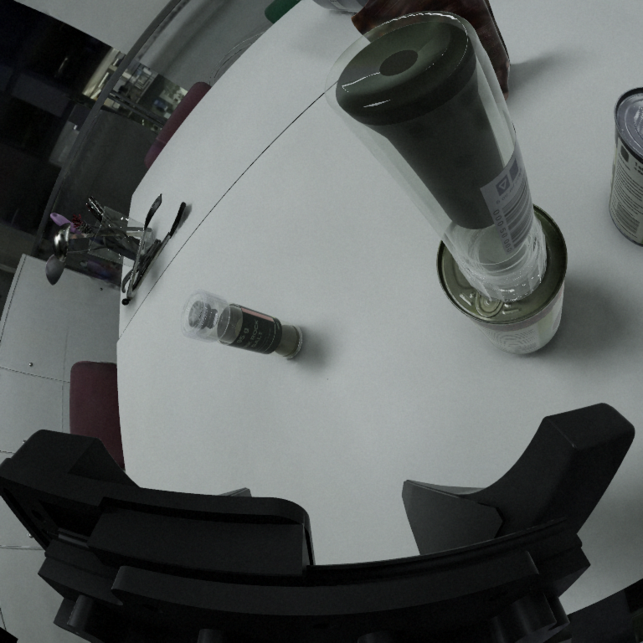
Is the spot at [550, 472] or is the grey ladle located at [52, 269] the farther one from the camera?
grey ladle located at [52, 269]
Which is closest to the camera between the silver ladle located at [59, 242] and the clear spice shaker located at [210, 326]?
clear spice shaker
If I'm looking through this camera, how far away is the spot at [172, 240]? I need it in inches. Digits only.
28.1
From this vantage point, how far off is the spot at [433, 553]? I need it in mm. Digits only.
35
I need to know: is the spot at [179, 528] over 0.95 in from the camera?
yep
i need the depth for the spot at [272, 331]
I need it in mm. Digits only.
343
